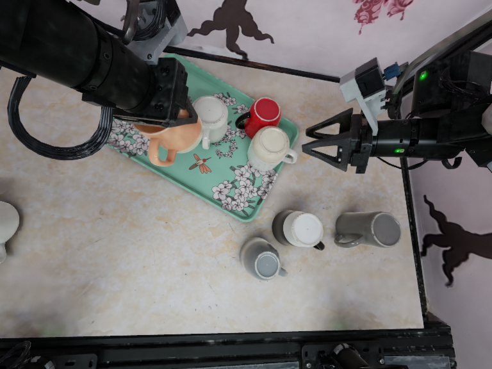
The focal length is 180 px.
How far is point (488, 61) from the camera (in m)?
0.221
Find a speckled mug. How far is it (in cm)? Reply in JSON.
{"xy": [270, 152], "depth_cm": 39.4}
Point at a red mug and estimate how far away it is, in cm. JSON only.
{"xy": [264, 113], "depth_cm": 42.7}
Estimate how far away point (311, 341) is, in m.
0.424
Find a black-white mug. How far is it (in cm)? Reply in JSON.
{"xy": [288, 226], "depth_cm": 37.9}
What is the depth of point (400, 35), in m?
0.504
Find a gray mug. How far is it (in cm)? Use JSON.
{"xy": [364, 233], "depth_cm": 39.2}
